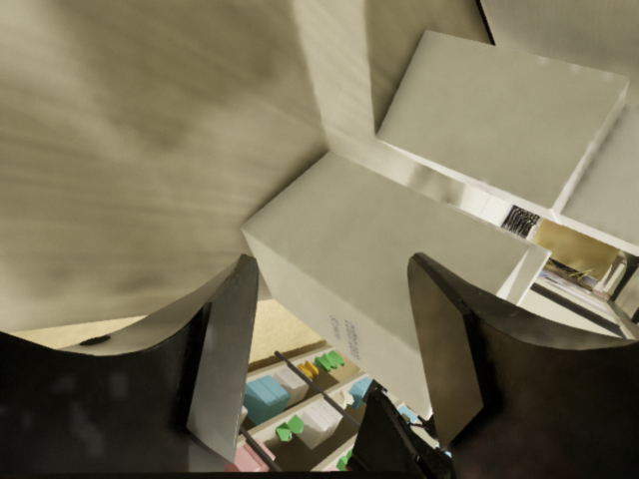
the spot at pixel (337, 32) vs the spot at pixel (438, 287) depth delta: 13.3 cm.
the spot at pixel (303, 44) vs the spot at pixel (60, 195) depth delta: 6.0 cm.
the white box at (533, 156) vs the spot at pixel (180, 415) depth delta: 18.5 cm.
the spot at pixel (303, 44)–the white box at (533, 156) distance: 16.8 cm.
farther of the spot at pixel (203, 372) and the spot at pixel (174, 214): The spot at pixel (174, 214).
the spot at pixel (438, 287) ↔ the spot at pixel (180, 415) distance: 7.0 cm.
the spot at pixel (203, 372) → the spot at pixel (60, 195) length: 12.1 cm.
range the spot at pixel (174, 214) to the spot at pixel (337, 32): 14.6 cm.
